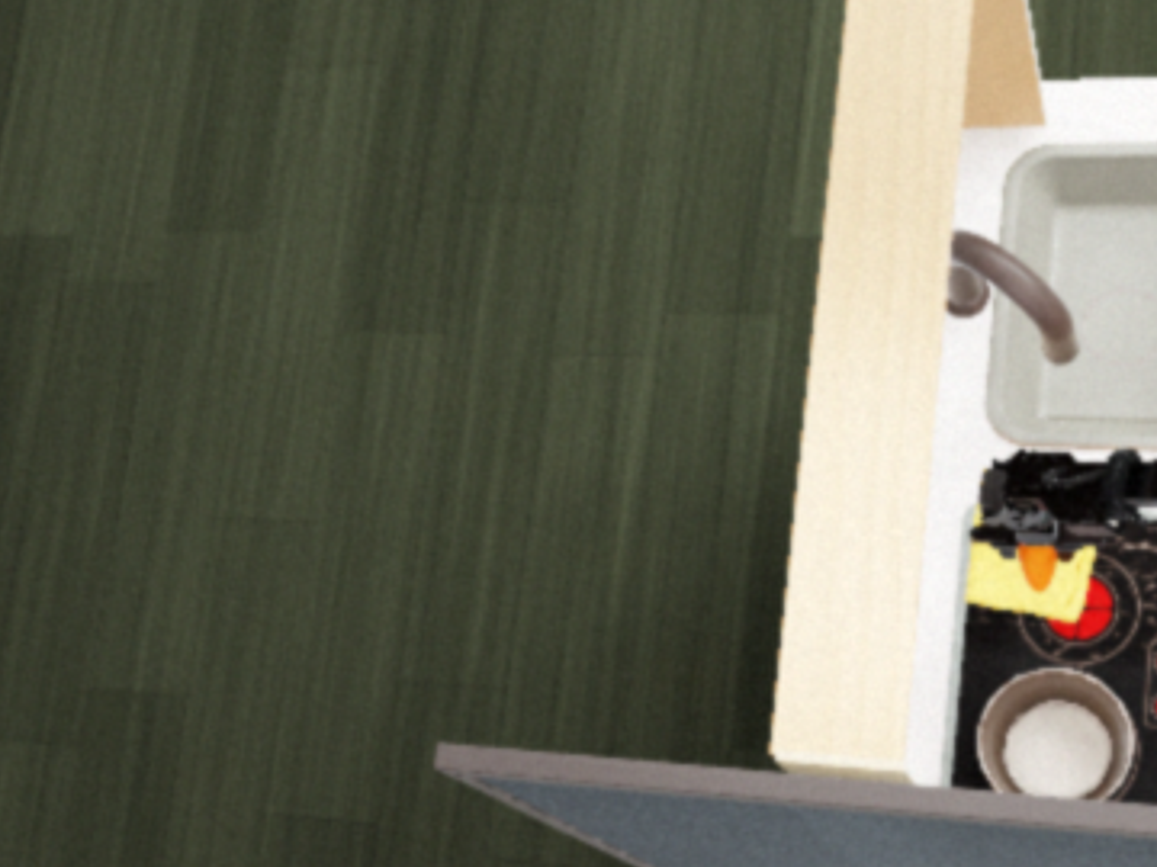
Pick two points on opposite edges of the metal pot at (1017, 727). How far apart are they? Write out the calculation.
Real size ≈ 11.7 cm
Edges: (977, 733), (1133, 733)
Apparent size = 1133 − 977 = 156 px
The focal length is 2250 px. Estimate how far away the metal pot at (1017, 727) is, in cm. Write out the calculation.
Depth = focal length × real size ÷ apparent size = 2250 × 11.7 ÷ 156 = 168.8 cm
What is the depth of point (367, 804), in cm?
255.0
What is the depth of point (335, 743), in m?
2.581
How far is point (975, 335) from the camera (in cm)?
190.4
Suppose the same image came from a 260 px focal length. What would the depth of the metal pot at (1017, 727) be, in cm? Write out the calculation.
Depth = focal length × real size ÷ apparent size = 260 × 11.7 ÷ 156 = 19.5 cm
